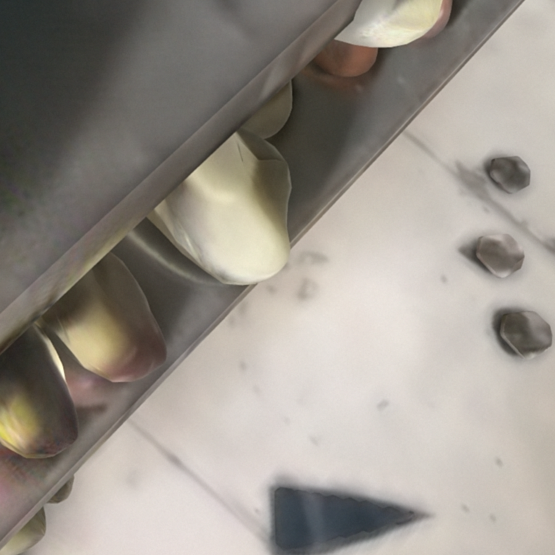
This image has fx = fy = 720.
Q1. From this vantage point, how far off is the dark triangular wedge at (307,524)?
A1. 49.2cm

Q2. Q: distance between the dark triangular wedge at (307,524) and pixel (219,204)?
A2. 26.1cm

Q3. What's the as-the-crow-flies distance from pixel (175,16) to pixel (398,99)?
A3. 29.0cm

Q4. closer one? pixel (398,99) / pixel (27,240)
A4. pixel (27,240)

